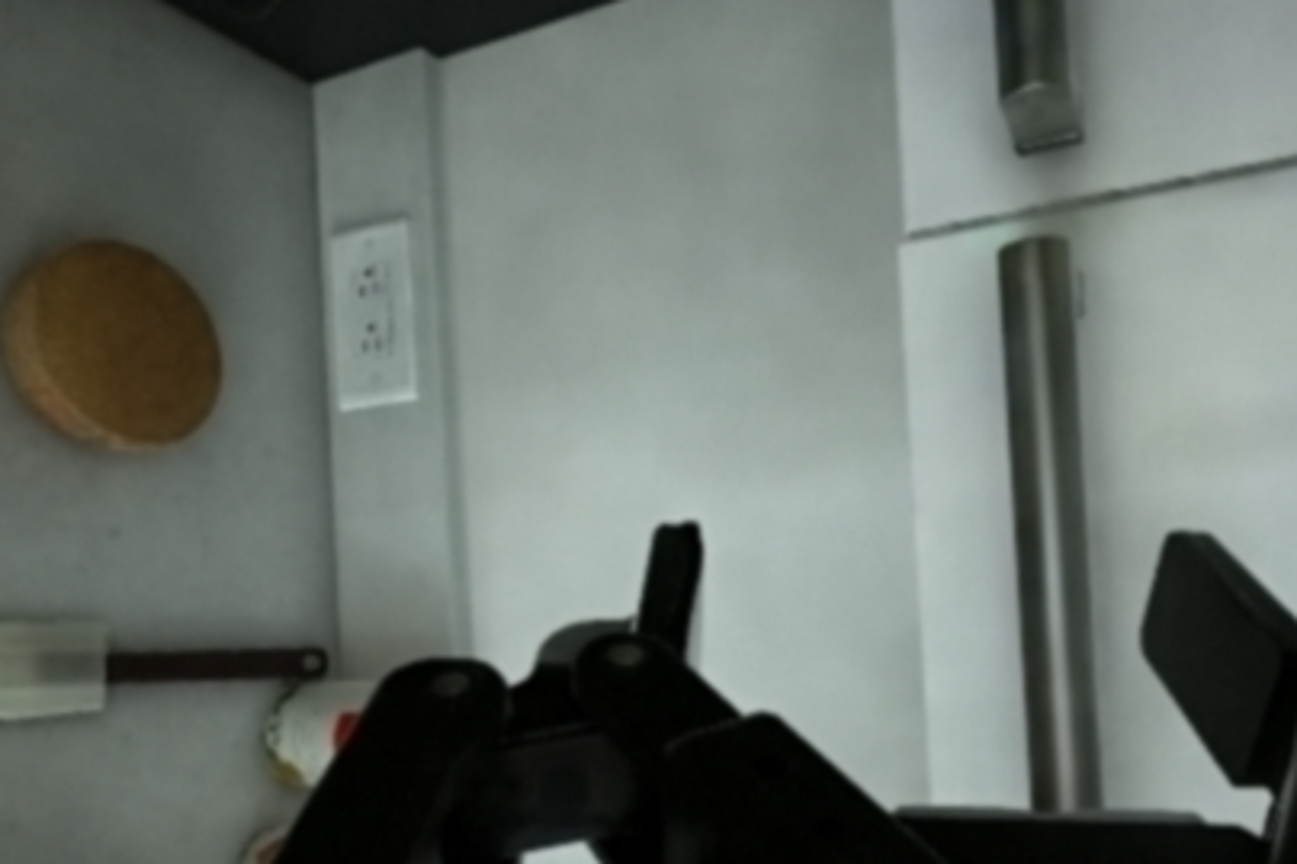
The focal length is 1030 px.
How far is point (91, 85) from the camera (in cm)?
59.9
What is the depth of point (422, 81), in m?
0.71
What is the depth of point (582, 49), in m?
0.69
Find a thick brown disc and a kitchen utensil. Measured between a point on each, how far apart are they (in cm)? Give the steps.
Thick brown disc: at (158, 345), depth ≈ 59.5 cm
Kitchen utensil: at (52, 660), depth ≈ 55.0 cm
Difference in the image plane ≈ 18.1 cm
Depth difference = 59.5 - 55.0 = 4.5 cm
Total distance = √(difference in the image plane² + depth difference²) = √(18.1² + 4.5²) = 18.7 cm
